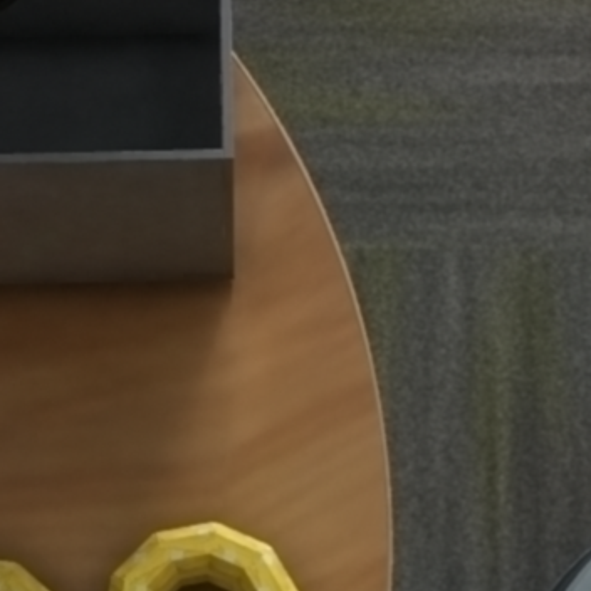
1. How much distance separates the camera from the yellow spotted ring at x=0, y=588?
645 mm
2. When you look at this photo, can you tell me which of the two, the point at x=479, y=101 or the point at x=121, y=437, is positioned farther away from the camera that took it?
The point at x=479, y=101
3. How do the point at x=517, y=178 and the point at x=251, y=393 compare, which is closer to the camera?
The point at x=251, y=393
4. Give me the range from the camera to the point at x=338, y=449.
683 mm
